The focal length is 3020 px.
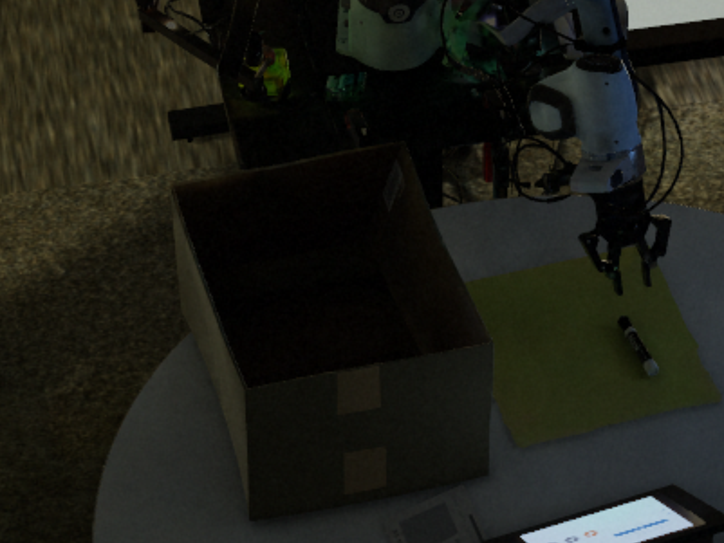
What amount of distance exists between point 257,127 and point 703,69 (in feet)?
5.28

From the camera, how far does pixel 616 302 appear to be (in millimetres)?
4598

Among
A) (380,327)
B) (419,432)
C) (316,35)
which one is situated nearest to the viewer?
(419,432)

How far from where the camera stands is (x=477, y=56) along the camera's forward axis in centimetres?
490.7

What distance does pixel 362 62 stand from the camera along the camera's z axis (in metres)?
4.85

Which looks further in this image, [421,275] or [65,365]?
[65,365]

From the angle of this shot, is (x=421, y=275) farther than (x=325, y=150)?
No

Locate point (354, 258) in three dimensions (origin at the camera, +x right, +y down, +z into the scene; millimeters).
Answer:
(-11, -19, 4617)

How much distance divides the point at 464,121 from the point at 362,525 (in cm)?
81.5

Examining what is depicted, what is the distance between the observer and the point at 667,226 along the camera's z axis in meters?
4.45

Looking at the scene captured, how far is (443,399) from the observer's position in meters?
4.21

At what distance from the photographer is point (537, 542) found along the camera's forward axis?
13.718ft

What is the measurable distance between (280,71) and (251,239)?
38.9 cm

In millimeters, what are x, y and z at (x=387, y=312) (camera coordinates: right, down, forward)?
(38, 63, 4586)

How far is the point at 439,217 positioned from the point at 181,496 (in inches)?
27.80

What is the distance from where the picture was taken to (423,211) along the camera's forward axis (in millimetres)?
4394

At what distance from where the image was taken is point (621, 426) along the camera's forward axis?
14.456ft
